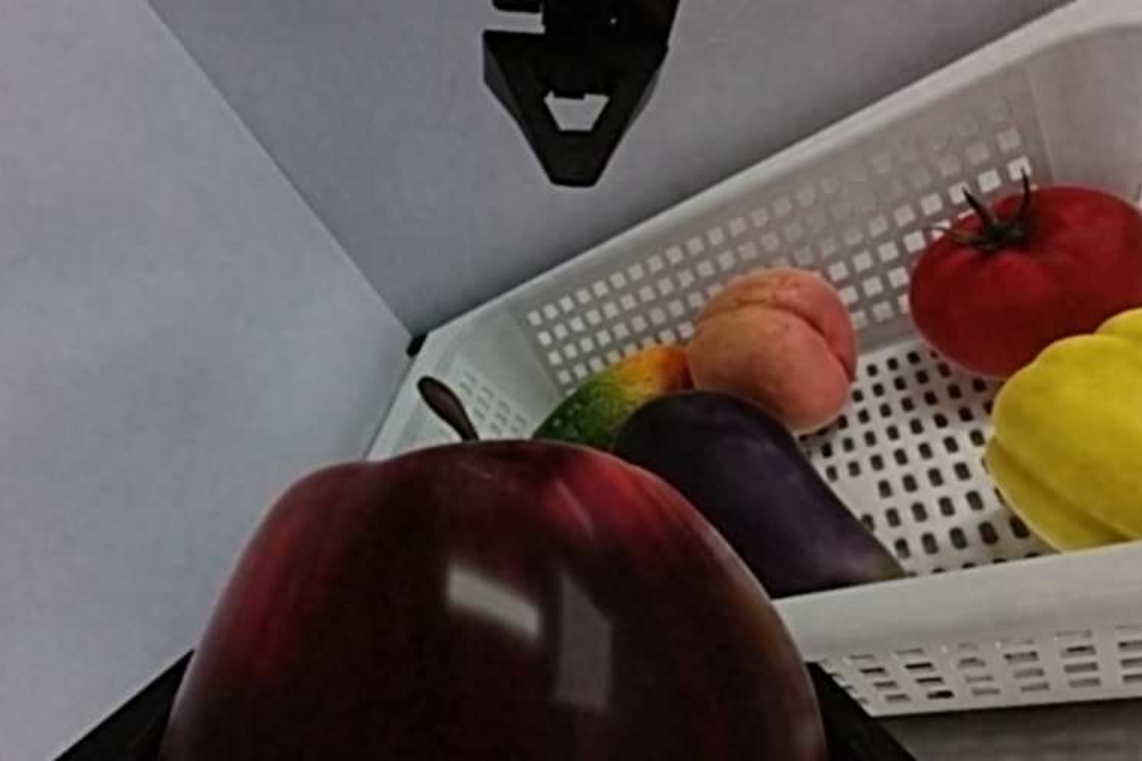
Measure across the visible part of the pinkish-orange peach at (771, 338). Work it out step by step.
Physical size ≈ 7.8 cm
Endpoints: (703, 306), (854, 378)
Size in the image = √((854 - 703)² + (378 - 306)²) = 167 px
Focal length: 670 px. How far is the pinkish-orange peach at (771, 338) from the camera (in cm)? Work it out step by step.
Distance = focal length × physical size / size in the image = 670 × 7.8 / 167 = 31.3 cm
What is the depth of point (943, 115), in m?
0.298
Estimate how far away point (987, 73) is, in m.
0.287
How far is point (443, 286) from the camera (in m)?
0.808
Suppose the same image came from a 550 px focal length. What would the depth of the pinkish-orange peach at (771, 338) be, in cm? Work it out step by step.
Distance = focal length × physical size / size in the image = 550 × 7.8 / 167 = 25.7 cm
